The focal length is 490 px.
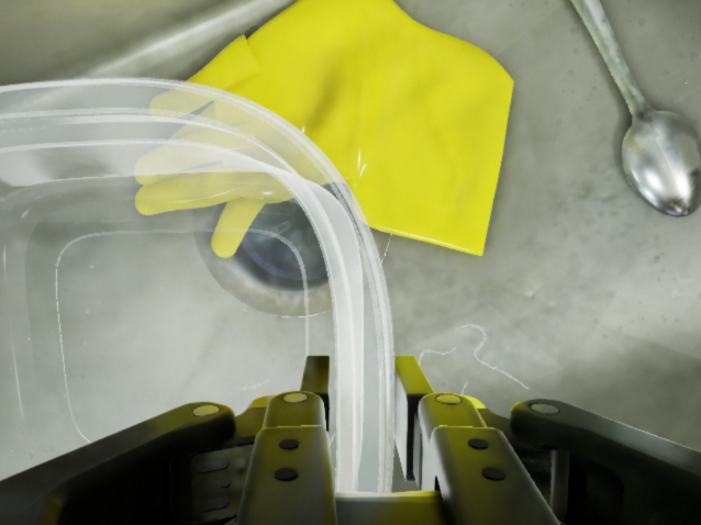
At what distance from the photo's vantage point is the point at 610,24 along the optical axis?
0.826ft

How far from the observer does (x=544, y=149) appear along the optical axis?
0.866ft

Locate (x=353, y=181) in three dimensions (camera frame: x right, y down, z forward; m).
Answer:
(0.001, -0.045, 0.272)

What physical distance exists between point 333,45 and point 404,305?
0.148 metres

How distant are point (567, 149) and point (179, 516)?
0.821 feet

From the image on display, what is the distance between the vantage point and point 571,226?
26.7 centimetres

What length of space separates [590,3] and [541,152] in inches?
2.91

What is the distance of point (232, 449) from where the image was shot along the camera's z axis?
0.308 feet

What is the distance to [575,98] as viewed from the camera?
259 millimetres

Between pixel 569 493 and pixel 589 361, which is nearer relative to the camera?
pixel 569 493

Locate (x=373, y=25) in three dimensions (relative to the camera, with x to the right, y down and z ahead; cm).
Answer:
(1.2, -12.3, 25.3)

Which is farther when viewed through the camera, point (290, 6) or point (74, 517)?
point (290, 6)

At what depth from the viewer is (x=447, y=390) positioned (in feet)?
0.932

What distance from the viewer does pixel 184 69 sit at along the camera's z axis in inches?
10.79

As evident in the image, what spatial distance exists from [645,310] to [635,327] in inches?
0.42

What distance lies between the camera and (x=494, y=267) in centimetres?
27.5

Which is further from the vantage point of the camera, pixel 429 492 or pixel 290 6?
pixel 290 6
